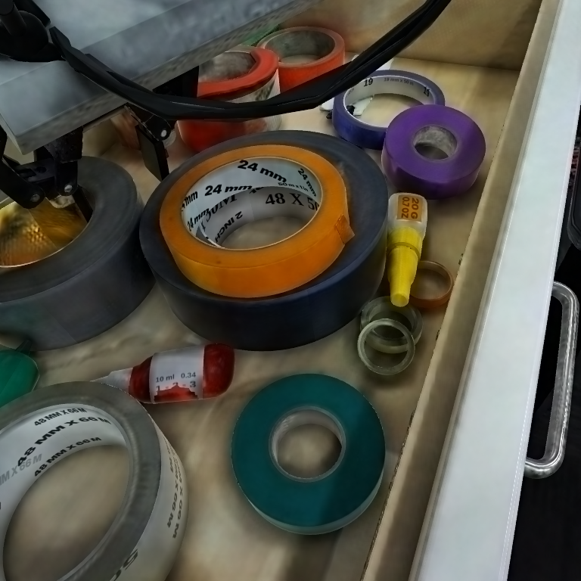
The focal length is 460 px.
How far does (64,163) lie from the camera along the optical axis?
0.25 meters

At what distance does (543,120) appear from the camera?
8.49 inches

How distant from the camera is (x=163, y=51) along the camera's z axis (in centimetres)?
13.7

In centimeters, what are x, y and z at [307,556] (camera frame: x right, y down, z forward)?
(0.7, 11.7, 20.4)

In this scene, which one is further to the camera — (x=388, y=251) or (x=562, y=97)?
(x=388, y=251)

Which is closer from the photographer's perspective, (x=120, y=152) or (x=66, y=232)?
(x=66, y=232)

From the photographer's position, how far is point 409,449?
0.15 meters

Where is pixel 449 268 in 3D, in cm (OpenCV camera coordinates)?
(10.2, -1.4, 29.6)

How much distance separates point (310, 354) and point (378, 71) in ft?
0.94

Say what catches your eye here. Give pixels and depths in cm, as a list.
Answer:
- teal tape roll [329,501]: 19.8 cm
- small glue bottle [165,372]: 23.6 cm
- purple tape roll [424,178]: 32.0 cm
- orange tape roll [294,256]: 22.1 cm

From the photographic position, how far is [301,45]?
0.49 m

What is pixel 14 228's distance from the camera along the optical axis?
0.28m

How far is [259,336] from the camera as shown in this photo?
25.7 cm

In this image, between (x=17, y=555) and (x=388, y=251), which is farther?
(x=388, y=251)

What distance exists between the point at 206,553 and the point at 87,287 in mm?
152

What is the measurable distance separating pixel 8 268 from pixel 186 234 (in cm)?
11.0

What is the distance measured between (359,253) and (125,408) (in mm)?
137

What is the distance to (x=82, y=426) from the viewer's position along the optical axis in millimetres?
224
